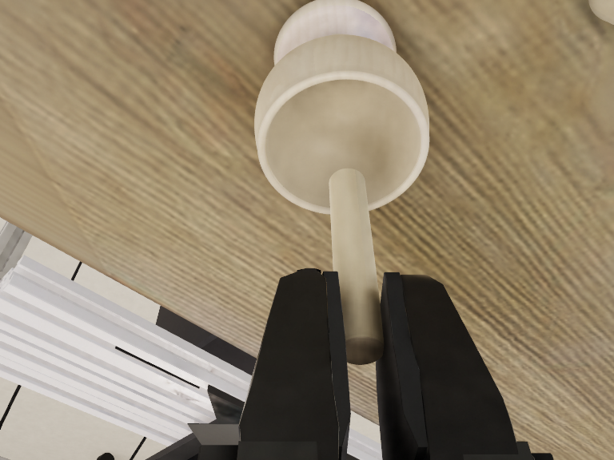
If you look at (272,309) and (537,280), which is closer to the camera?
(272,309)

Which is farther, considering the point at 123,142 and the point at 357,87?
the point at 123,142

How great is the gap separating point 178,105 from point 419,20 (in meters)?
0.09

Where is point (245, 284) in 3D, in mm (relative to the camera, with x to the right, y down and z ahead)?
(-29, 26, 273)

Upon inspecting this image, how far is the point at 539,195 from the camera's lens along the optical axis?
9.23 inches

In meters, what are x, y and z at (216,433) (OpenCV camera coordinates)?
(-0.056, 0.126, 0.350)

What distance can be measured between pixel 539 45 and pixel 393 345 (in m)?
0.14

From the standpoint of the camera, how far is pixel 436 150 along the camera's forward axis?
22.0 cm

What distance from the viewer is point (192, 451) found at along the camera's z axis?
0.37 meters

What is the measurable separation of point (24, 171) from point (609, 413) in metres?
0.35

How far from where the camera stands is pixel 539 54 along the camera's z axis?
0.633ft

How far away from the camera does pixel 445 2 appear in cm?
18.1

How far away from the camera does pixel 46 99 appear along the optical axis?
205 mm

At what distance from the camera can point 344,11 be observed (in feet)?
0.58

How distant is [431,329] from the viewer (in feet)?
0.30

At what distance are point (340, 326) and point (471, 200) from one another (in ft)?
0.52
